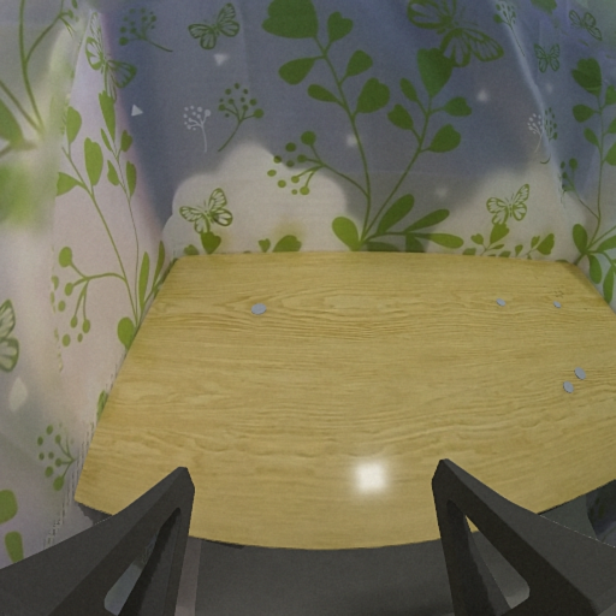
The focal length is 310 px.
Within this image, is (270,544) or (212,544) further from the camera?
(212,544)

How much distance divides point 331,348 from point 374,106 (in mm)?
388

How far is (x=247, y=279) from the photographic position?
57.9 cm

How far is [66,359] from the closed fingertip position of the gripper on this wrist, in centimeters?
33.3

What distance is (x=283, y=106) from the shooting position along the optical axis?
422mm

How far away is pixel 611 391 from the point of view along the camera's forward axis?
0.333 meters

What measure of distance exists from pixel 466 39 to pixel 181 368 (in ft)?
2.252

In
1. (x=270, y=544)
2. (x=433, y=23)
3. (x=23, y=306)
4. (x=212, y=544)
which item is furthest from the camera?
(x=212, y=544)

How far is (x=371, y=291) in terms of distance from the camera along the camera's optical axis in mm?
540

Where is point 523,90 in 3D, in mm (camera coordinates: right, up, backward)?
(372, 374, -344)

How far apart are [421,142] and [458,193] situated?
0.430 ft

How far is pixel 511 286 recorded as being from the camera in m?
0.541

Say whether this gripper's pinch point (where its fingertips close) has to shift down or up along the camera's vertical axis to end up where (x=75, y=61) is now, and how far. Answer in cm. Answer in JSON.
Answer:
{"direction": "up", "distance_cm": 35.7}

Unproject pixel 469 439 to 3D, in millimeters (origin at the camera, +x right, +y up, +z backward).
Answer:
(203, -166, -326)

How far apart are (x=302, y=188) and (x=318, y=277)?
16.8 centimetres

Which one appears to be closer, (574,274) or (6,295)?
(6,295)

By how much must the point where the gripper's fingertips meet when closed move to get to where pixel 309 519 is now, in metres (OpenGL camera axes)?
(0.000, -0.163, -0.179)

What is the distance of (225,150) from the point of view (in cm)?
48.4

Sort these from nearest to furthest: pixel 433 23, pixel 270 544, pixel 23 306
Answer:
pixel 23 306, pixel 270 544, pixel 433 23

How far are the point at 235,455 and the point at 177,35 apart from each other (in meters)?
0.634

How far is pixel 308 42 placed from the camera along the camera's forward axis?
0.341m

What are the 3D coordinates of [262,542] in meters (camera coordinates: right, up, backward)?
(-0.047, -0.244, -0.254)

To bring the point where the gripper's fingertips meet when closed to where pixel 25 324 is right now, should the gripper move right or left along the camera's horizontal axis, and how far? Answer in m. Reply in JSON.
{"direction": "left", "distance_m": 0.281}

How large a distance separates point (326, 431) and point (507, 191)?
1.823 feet

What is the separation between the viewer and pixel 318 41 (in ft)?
1.107

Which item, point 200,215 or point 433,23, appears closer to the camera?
point 433,23

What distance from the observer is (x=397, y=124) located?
430 millimetres
